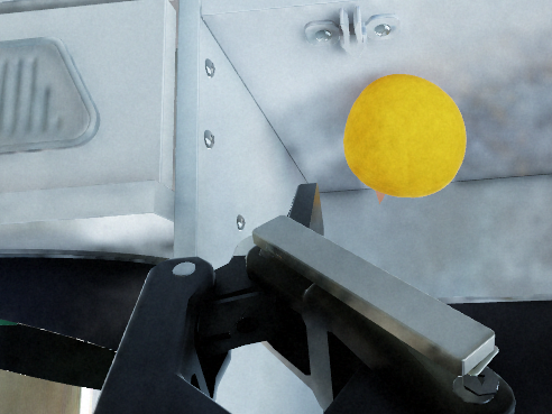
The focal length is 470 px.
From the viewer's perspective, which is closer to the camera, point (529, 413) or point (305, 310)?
point (529, 413)

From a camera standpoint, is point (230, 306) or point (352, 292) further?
point (230, 306)

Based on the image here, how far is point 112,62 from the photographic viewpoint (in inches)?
7.73

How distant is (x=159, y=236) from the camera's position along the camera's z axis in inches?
8.35

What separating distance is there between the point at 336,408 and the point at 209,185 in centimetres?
13.6

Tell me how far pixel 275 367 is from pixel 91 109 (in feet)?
0.535

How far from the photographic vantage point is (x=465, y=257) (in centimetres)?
40.7

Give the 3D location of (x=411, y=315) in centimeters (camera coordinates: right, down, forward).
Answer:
(2.0, 1.6, 6.7)

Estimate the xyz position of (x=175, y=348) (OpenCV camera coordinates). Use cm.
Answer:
(-1.6, 2.5, 8.5)

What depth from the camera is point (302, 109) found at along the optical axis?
284mm

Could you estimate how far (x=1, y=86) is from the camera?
0.205 m

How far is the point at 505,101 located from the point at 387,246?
0.194 metres

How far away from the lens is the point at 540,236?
1.288 ft

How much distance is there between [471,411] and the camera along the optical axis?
0.060m

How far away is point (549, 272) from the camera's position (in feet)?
1.258

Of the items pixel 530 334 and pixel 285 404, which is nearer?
pixel 530 334
